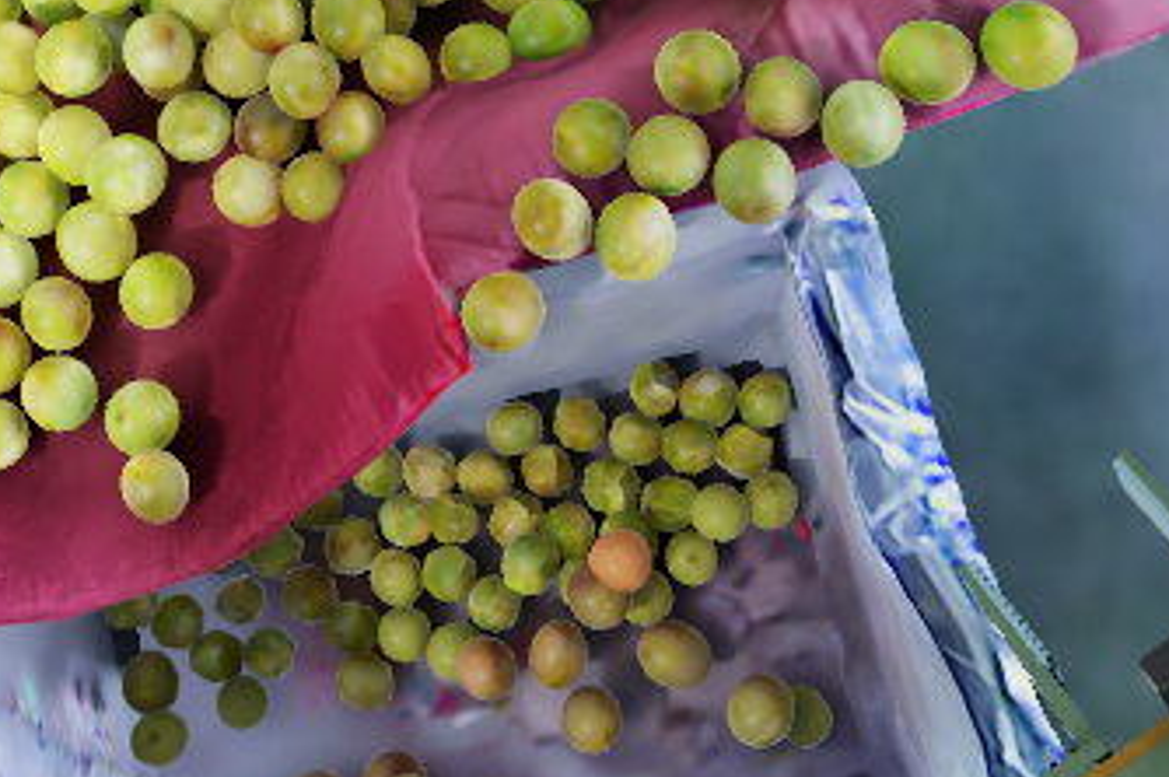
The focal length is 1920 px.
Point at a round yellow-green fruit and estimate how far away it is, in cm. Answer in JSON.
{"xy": [1051, 50], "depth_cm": 76.2}
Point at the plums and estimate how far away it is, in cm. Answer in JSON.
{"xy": [600, 596], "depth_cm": 104.5}
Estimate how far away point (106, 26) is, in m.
0.890
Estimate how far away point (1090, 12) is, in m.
0.792
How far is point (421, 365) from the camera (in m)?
0.798
